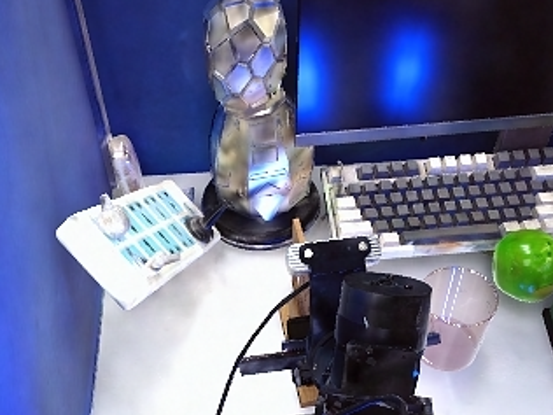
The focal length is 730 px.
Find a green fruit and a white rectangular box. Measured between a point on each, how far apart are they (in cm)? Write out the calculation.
Green fruit: pixel (534, 274), depth ≈ 78.3 cm
White rectangular box: pixel (146, 242), depth ≈ 71.5 cm
Gap across the image ≈ 41.0 cm
Depth gap = 78.3 - 71.5 = 6.8 cm
Straight-line distance = √(gap across the image² + depth gap²) = √(41.0² + 6.8²) = 41.6 cm
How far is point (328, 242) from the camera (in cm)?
57.6
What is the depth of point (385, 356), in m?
0.467
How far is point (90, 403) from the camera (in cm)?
78.3
